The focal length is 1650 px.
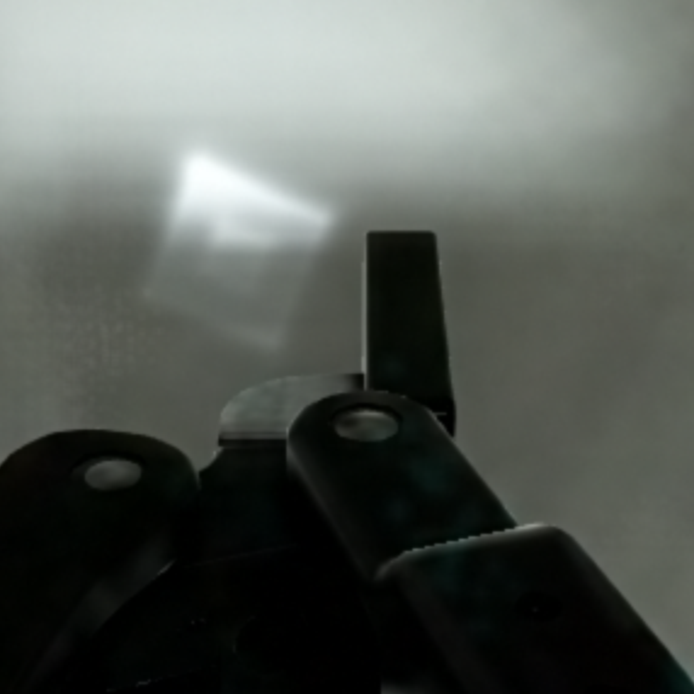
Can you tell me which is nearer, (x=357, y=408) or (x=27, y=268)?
(x=357, y=408)

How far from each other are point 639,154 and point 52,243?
7.9 centimetres

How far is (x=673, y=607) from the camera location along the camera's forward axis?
0.226 metres

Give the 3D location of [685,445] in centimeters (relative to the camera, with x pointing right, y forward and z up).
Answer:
(4.6, 22.5, -1.4)

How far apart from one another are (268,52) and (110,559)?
0.407 feet

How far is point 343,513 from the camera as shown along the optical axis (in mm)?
112

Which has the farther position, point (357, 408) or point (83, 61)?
point (83, 61)

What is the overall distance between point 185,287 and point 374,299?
0.255 feet

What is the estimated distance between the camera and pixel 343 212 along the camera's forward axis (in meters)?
0.222

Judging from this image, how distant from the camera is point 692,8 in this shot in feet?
0.729

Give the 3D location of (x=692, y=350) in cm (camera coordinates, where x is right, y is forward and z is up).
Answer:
(4.7, 22.4, -0.1)

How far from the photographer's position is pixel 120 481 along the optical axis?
117mm

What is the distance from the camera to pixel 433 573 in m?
0.098

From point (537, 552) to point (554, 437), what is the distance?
12.5 centimetres

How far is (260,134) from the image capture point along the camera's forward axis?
0.221 m

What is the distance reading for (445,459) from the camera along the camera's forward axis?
11.7cm

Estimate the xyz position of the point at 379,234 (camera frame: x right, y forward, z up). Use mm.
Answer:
(3, 161, 11)

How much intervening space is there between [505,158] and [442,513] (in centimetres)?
11.8

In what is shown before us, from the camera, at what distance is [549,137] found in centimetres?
22.2

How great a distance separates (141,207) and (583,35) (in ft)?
0.209
